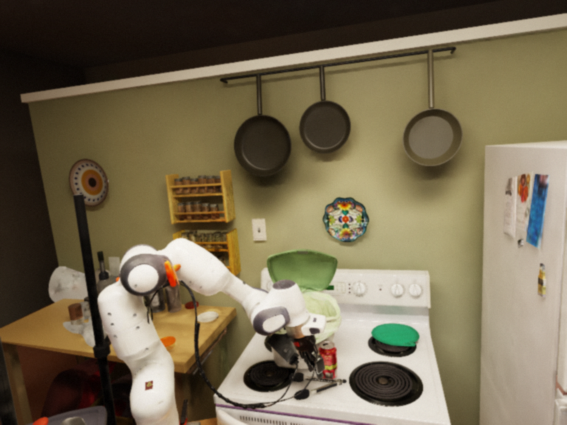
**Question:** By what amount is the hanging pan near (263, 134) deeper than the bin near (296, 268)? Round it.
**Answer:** 24 centimeters

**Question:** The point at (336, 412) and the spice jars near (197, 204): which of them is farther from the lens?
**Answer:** the spice jars near (197, 204)

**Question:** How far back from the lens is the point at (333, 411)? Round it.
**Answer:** 115 centimeters

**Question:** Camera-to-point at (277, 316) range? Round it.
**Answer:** 108 centimeters

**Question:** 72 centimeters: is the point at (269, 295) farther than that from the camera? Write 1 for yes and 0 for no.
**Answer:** 1

